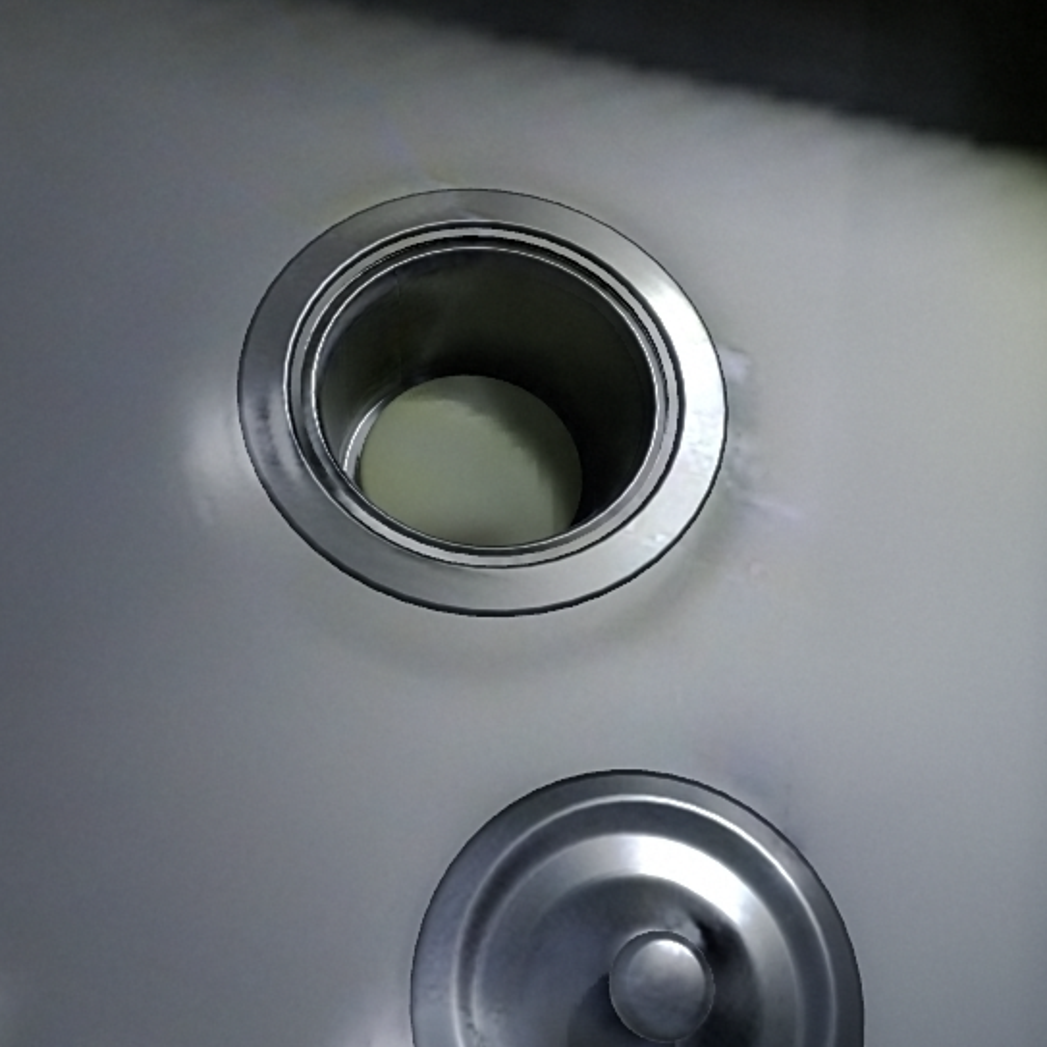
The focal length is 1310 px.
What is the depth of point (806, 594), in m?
0.258
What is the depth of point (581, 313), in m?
0.289
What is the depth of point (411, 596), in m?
0.248
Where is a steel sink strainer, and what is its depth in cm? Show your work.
Pixel: (639, 930)
Opposite edges: (408, 1012), (863, 1012)
Span in pixels = 863 - 408 = 455 px
Physical span ~ 7.8 cm
Depth = focal length * physical span / span in pixels = 1310 * 7.8 / 455 = 22.5 cm
